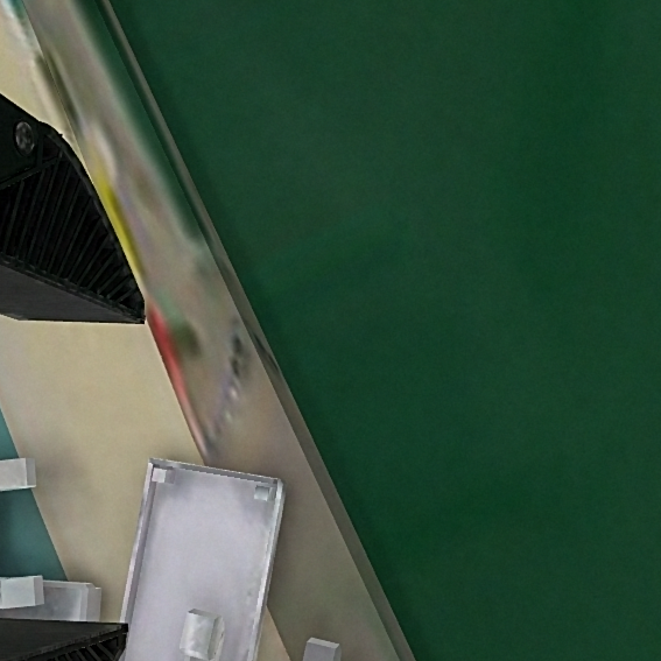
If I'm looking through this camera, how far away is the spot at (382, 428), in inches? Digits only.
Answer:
11.2
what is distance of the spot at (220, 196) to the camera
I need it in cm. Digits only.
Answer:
30.7
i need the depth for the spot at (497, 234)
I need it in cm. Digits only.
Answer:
28.6
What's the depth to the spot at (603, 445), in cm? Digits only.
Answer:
26.9
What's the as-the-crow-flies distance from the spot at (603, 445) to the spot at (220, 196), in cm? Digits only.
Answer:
13.5
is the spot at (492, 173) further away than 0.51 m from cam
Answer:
Nope
